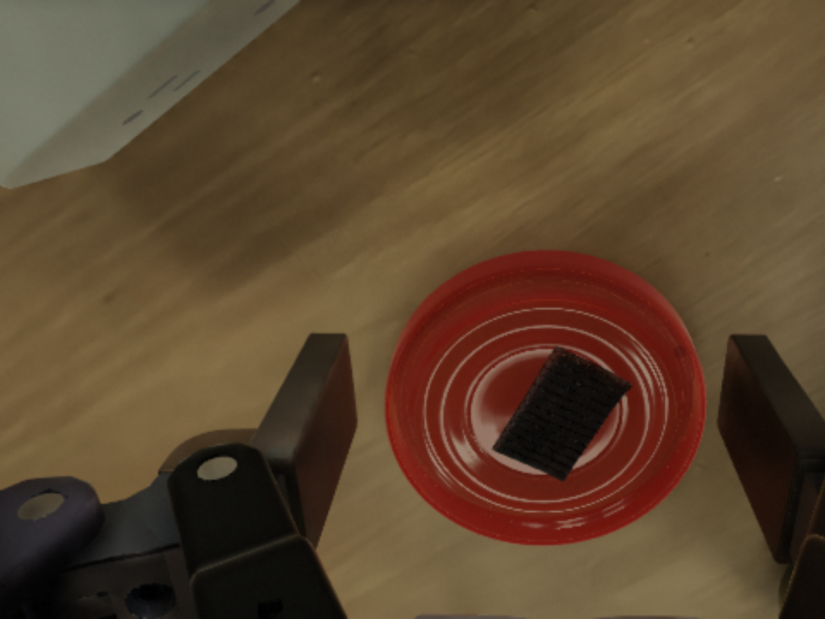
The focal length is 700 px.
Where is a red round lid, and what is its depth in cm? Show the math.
Location: (518, 437)
Edges: (385, 397), (705, 397)
Apparent size = 705 - 385 = 320 px
True size ~ 8.8 cm
Distance from the camera = focal length * true size / apparent size = 700 * 8.8 / 320 = 19.3 cm
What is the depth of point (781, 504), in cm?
10.3
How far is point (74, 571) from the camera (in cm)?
8.1
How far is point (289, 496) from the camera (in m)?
0.099
